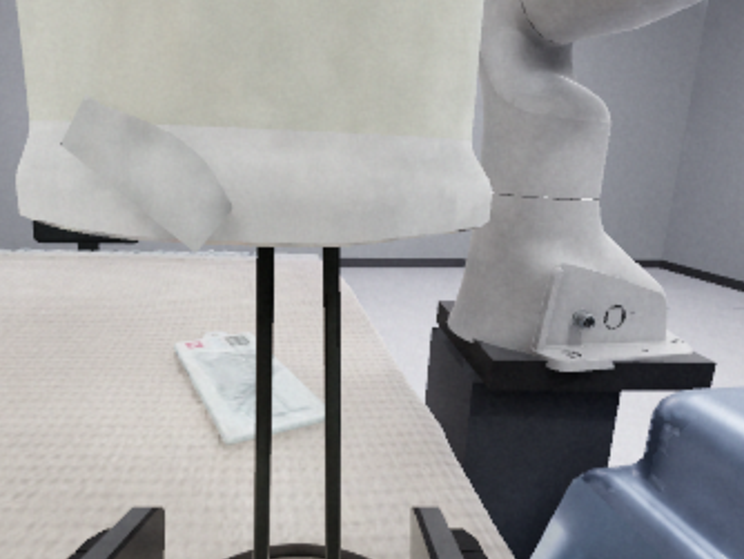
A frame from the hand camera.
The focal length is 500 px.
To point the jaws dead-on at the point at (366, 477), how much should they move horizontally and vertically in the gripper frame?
28 millimetres to the right; 47 millimetres down.
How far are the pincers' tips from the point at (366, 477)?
186 millimetres.
